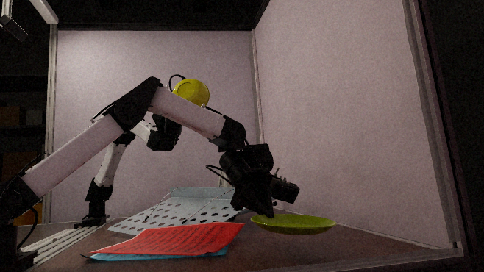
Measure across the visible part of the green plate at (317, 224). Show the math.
True size ~ 13.7 cm
Opposite edges: (256, 224), (335, 224)
Size in the image = 335 - 256 = 79 px
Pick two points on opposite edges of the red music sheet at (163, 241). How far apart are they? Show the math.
True size ~ 31.7 cm
Opposite edges: (100, 248), (236, 235)
Size in the image = sqrt((236 - 100)**2 + (248 - 235)**2) = 137 px
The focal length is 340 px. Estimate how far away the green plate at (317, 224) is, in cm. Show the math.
Depth = focal length * true size / size in the image = 340 * 13.7 / 79 = 59.0 cm
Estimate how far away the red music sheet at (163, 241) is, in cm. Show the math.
Depth = focal length * true size / size in the image = 340 * 31.7 / 137 = 78.7 cm
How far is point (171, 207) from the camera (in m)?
1.09
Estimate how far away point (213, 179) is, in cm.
165.9
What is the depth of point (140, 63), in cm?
172.5
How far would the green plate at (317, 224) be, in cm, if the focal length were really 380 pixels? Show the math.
Depth = focal length * true size / size in the image = 380 * 13.7 / 79 = 65.9 cm
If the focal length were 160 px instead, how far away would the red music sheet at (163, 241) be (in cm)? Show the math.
Depth = focal length * true size / size in the image = 160 * 31.7 / 137 = 37.0 cm
